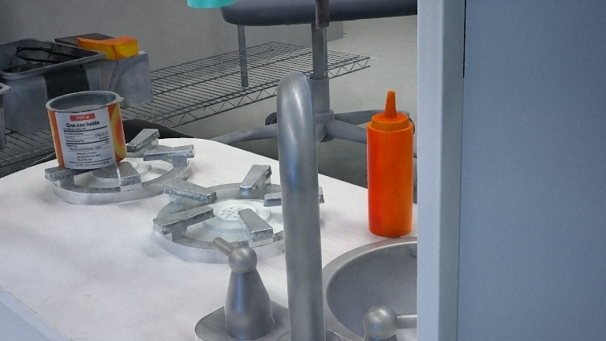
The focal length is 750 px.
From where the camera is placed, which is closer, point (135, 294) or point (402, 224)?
point (135, 294)

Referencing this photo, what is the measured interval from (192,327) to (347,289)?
122mm

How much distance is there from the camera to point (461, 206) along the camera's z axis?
0.235 m

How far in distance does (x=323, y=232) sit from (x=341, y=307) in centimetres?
8.1

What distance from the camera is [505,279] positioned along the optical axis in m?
0.231

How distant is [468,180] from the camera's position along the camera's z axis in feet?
0.755

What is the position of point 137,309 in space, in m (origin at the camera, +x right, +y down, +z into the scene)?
(-0.110, 0.092, 0.501)

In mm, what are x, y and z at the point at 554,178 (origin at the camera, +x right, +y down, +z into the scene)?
(70, 2, 209)

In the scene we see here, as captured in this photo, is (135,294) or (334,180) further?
(334,180)

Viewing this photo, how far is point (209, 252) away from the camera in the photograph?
554 millimetres

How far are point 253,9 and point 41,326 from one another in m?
1.132

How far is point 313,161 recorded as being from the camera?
1.220 feet

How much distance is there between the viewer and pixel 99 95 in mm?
718

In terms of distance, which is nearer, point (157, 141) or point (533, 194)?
point (533, 194)

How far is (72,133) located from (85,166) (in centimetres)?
3.2

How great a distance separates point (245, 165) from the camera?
744 millimetres

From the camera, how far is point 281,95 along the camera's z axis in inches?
15.18
